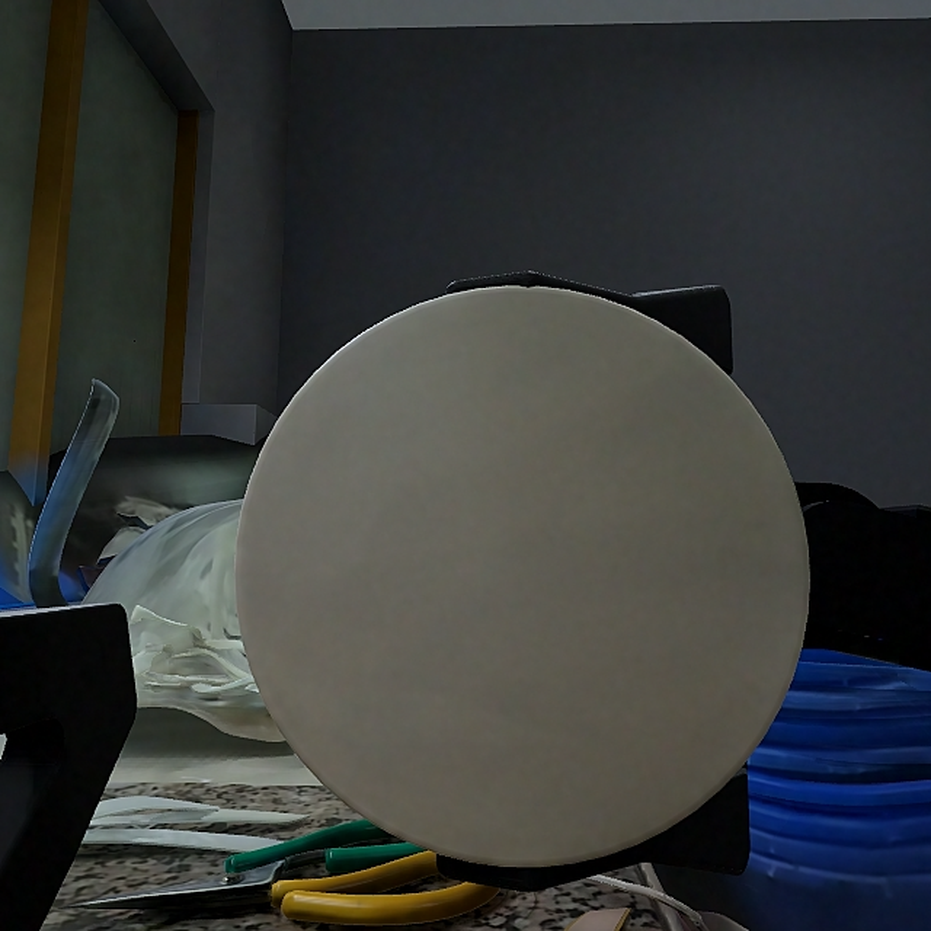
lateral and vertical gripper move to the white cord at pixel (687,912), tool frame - right: 0.085m and down: 0.220m
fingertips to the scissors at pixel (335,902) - 0.283m
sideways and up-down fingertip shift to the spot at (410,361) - left: 0.019m and up: 0.031m
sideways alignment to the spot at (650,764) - right: 0.014m
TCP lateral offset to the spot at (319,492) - left: 0.031m
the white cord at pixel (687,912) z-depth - 0.310m
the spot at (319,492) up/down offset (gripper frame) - up: 0.014m
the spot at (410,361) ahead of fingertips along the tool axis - 0.028m
